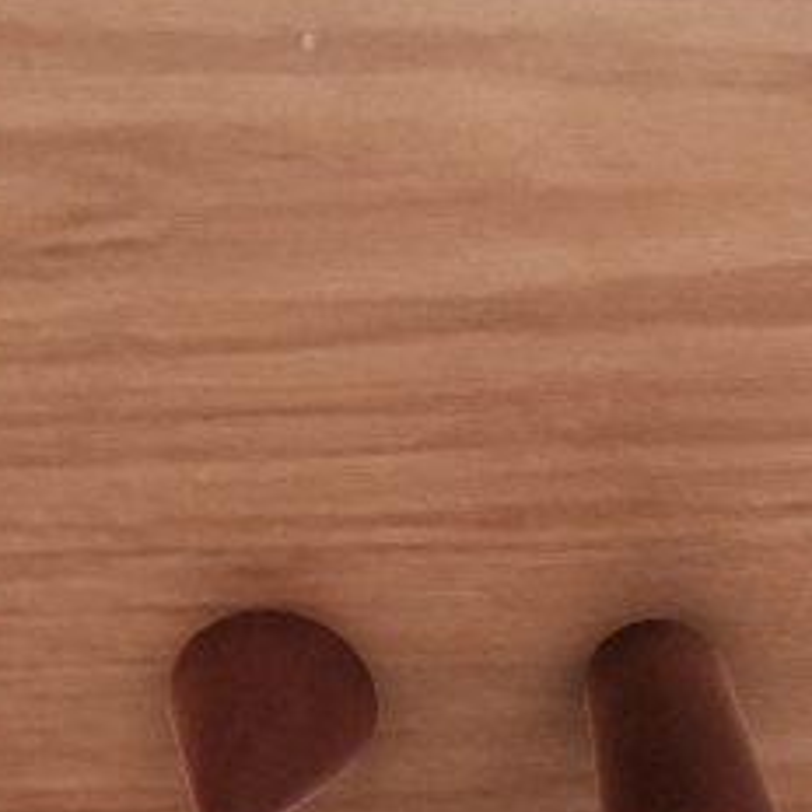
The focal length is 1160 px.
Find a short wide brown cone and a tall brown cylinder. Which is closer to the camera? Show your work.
Short wide brown cone: pixel (267, 736), depth ~ 19.5 cm
Tall brown cylinder: pixel (666, 775), depth ~ 16.8 cm
Comparison: 16.8 < 19.5
Closer to the camera: tall brown cylinder
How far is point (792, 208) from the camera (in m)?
0.19
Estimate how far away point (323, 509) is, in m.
0.21
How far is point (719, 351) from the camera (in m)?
0.20
